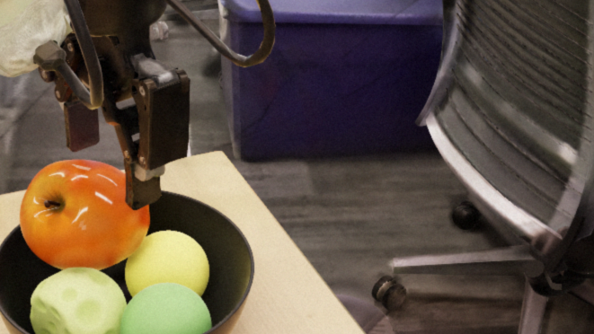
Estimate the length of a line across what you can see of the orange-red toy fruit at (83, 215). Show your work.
True span ≈ 8.5 cm
Edges: (19, 215), (149, 215)
Span in the image = 149 − 19 = 130 px
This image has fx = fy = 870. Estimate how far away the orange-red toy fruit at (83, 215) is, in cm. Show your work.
Depth = focal length × true span / span in the image = 870 × 8.5 / 130 = 56.9 cm
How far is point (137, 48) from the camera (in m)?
0.489
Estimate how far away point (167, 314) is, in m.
0.547
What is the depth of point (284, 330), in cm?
63.1
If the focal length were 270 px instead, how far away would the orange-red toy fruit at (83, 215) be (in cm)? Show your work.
Depth = focal length × true span / span in the image = 270 × 8.5 / 130 = 17.7 cm
